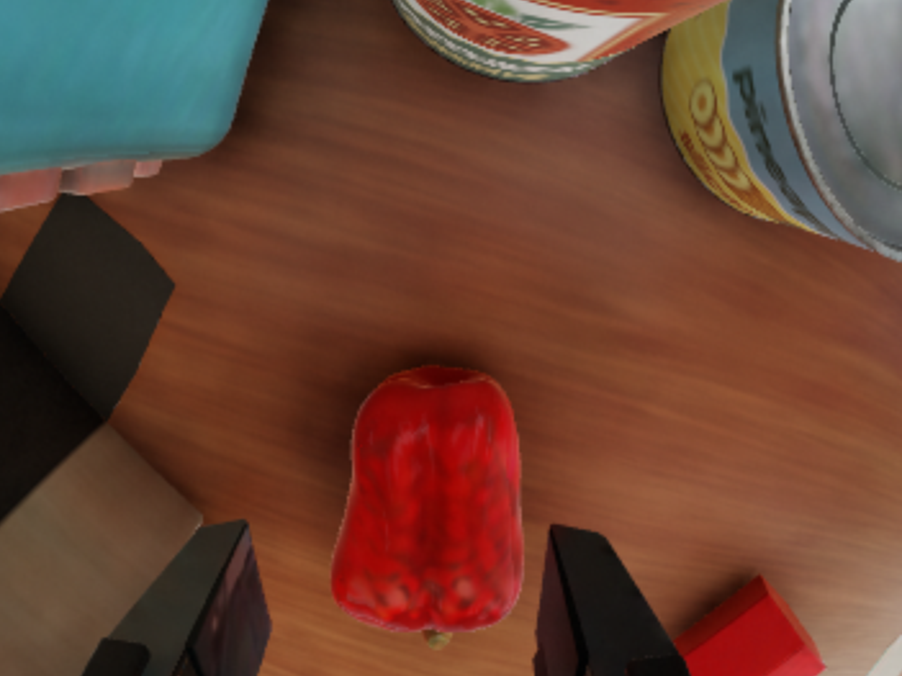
1. Horizontal and vertical move so the jaws point at the spot at (24,350)?
Correction is 11.0 centimetres to the left and 2.9 centimetres up.
2. The red bell pepper at (407,571) sideways from the fingers: how far?
My estimate is 0.1 centimetres to the right.
3. What is the separation between the fingertips and the spot at (697,29)?
The spot at (697,29) is 12.6 centimetres away.
4. How much should the claw move across and up or down to aim at the spot at (340,3)?
It needs 1.5 centimetres to the left and 11.0 centimetres up.
5. I want to know how far the red bell pepper at (407,571) is from the camera.
It's roughly 12.4 centimetres from the lens.
